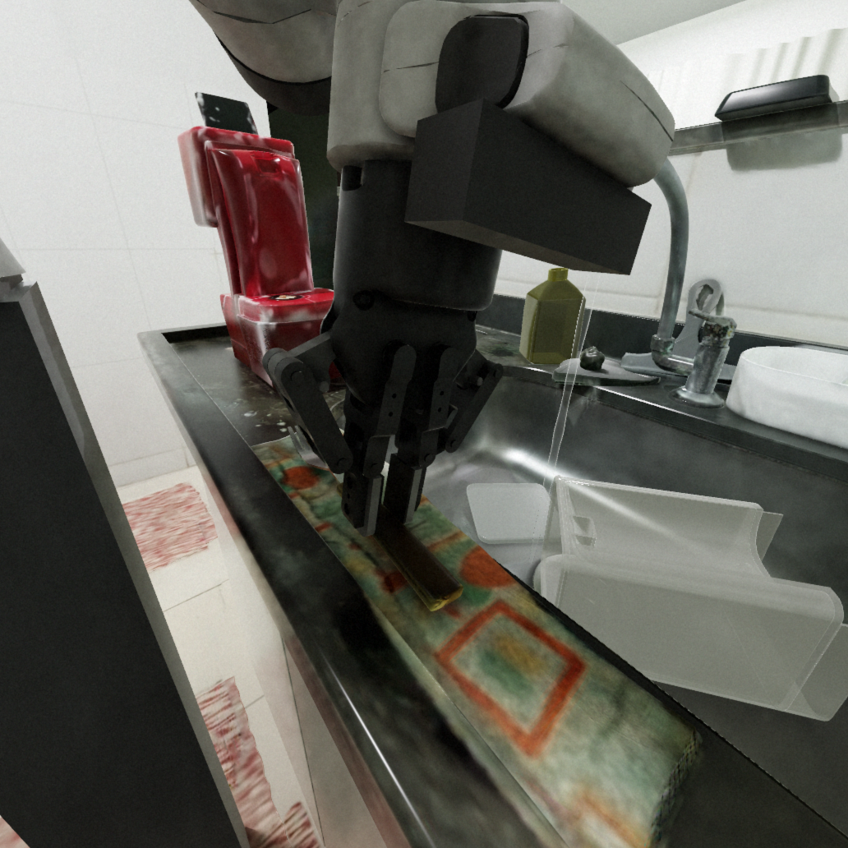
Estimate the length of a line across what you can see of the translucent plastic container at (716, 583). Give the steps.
Actual size: about 14.9 cm
Edge pixels: (691, 689), (736, 500)
Size in the image = sqrt((736 - 691)^2 + (689 - 500)^2) = 194 px
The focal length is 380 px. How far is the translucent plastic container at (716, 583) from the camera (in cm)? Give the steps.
Depth = focal length * actual size / size in the image = 380 * 14.9 / 194 = 29.2 cm
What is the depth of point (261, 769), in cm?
84.6
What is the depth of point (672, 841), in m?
0.12
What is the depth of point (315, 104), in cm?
23.0
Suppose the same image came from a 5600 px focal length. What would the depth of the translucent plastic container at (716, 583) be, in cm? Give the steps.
Depth = focal length * actual size / size in the image = 5600 * 14.9 / 194 = 430.1 cm
